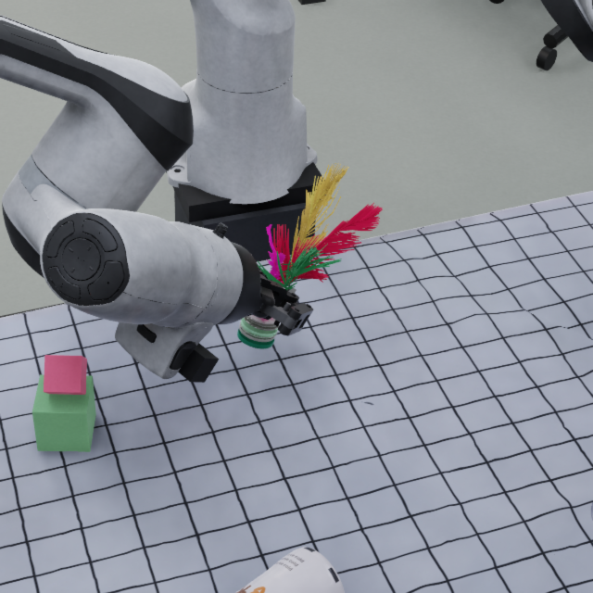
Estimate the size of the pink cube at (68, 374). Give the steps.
Real size ~ 3.9 cm
Edge pixels: (44, 374), (86, 375)
Size in the image = sqrt((86 - 44)**2 + (375 - 374)**2) = 42 px
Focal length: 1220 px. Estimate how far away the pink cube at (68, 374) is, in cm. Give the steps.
Depth = focal length * real size / size in the image = 1220 * 3.9 / 42 = 113.3 cm
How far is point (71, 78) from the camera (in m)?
0.91
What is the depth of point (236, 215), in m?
1.45
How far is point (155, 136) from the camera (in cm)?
94.7
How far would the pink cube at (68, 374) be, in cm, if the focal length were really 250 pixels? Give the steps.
Depth = focal length * real size / size in the image = 250 * 3.9 / 42 = 23.2 cm
